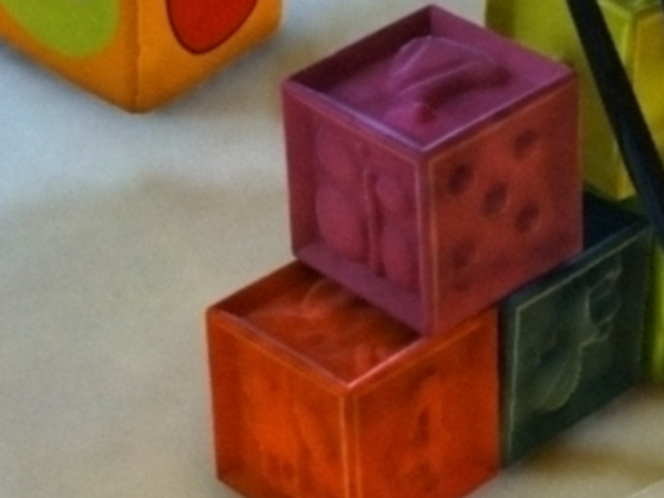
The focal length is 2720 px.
Prompt: Compared with the point at column 27, row 163, is the point at column 303, row 385 closer to the camera? (yes/no)
Response: Yes

Prompt: Where along the depth axis is the magenta block at column 436, row 188, counting from the camera? Reply in plain English.
Response: Around 65.5 cm.

Prompt: The magenta block at column 436, row 188 to the red block at column 309, row 413, how far? Reply in plain English.
Response: Close to 6.6 cm.

Prompt: Distance of the red block at column 309, row 413 from the lens? Reply in plain English.
Response: Maybe 67.4 cm.

Prompt: Report the depth value at the point at column 453, row 360. Reply in plain English.
Response: Roughly 68.5 cm from the viewpoint.

Prompt: What depth does the camera see the point at column 400, row 413 at? Reply in plain English.
Response: Approximately 67.8 cm.

Prompt: Estimate the camera's range to the point at column 112, row 466. Reply in plain English.
Response: Around 72.0 cm.

Prompt: Find the real distance, not the image one, between the point at column 513, row 59 and the point at column 332, row 59. Reply in plain English.
Response: Approximately 4.5 cm.

